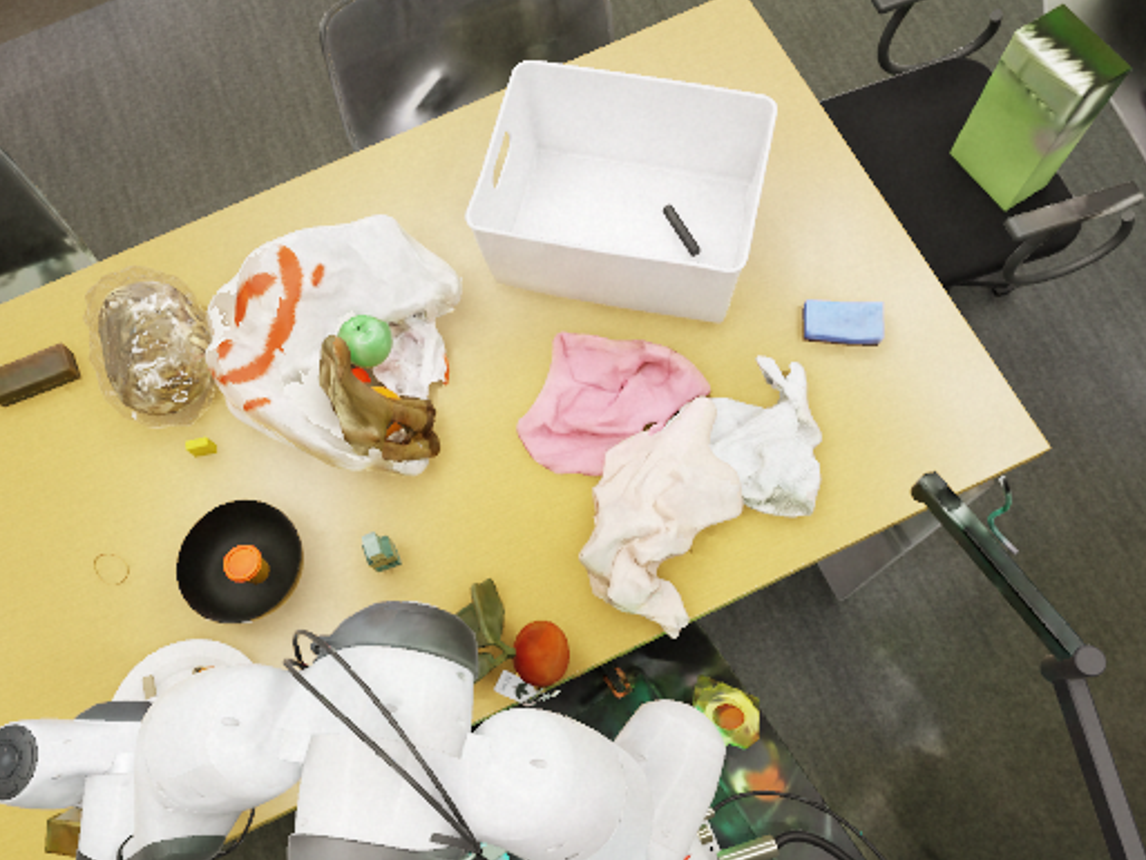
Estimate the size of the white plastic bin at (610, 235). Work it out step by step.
Physical size ≈ 40.3 cm
Edge pixels: (484, 163), (756, 213)
Size in the image = sqrt((756 - 484)^2 + (213 - 163)^2) = 277 px
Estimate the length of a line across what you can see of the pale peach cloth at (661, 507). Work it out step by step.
Physical size ≈ 31.8 cm
Edge pixels: (614, 606), (712, 402)
Size in the image = sqrt((712 - 614)^2 + (606 - 402)^2) = 226 px
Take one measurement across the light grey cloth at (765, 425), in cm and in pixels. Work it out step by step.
Physical size ≈ 21.7 cm
Edge pixels: (761, 513), (769, 357)
Size in the image = sqrt((769 - 761)^2 + (513 - 357)^2) = 156 px
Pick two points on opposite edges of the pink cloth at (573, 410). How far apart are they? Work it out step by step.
Physical size ≈ 23.5 cm
Edge pixels: (526, 448), (657, 344)
Size in the image = sqrt((657 - 526)^2 + (448 - 344)^2) = 167 px
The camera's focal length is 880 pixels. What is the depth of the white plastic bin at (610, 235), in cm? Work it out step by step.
Distance = focal length * physical size / size in the image = 880 * 40.3 / 277 = 128.0 cm
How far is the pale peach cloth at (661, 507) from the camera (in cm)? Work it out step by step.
Distance = focal length * physical size / size in the image = 880 * 31.8 / 226 = 123.8 cm
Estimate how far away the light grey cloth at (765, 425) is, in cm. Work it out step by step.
Distance = focal length * physical size / size in the image = 880 * 21.7 / 156 = 122.4 cm
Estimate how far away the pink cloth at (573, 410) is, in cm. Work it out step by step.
Distance = focal length * physical size / size in the image = 880 * 23.5 / 167 = 123.8 cm
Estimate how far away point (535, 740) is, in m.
0.607
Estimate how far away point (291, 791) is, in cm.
115.1
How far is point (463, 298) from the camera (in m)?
1.340
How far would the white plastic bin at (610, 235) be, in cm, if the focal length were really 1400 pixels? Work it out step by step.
Distance = focal length * physical size / size in the image = 1400 * 40.3 / 277 = 203.7 cm
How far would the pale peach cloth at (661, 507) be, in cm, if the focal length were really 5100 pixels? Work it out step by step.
Distance = focal length * physical size / size in the image = 5100 * 31.8 / 226 = 717.6 cm
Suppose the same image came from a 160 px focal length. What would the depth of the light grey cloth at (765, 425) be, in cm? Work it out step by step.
Distance = focal length * physical size / size in the image = 160 * 21.7 / 156 = 22.3 cm
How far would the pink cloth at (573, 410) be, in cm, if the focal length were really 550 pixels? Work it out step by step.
Distance = focal length * physical size / size in the image = 550 * 23.5 / 167 = 77.4 cm
